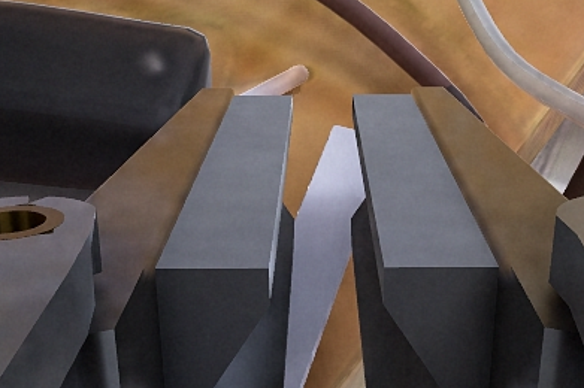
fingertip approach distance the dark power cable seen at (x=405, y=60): 2 inches
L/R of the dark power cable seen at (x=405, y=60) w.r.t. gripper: Right
